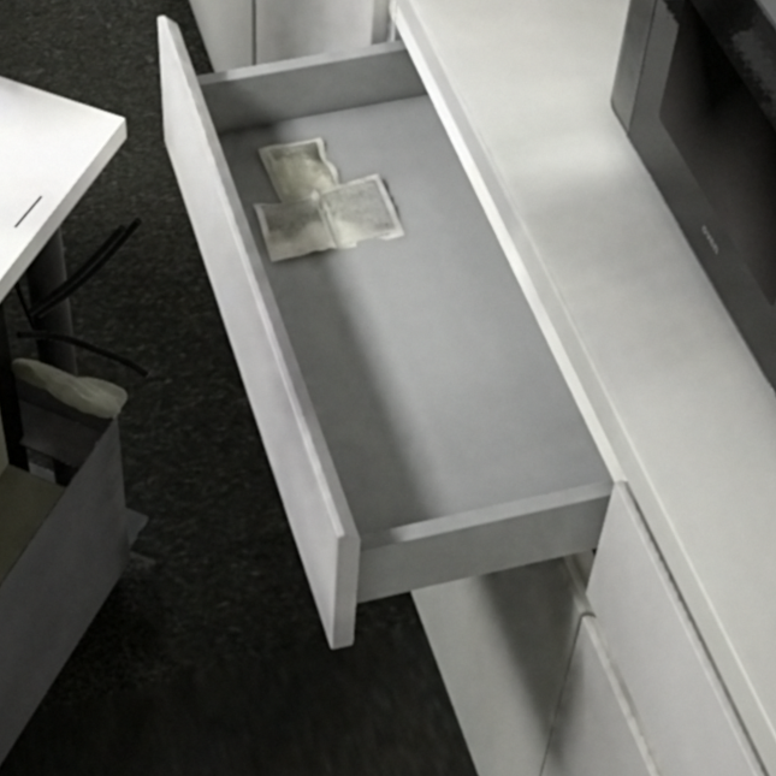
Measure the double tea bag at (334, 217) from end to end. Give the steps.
Physical span ≈ 12.5 cm
Opposite edges: (263, 234), (392, 204)
Span in the image = √((392 − 263)² + (234 − 204)²) = 132 px
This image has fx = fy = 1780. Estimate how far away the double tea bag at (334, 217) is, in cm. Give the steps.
Depth = focal length × physical span ÷ span in the image = 1780 × 12.5 ÷ 132 = 168.6 cm
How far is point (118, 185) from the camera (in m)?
2.682
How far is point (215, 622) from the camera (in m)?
2.193
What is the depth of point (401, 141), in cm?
172.6
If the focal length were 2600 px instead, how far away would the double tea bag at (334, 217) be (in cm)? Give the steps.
Depth = focal length × physical span ÷ span in the image = 2600 × 12.5 ÷ 132 = 246.2 cm
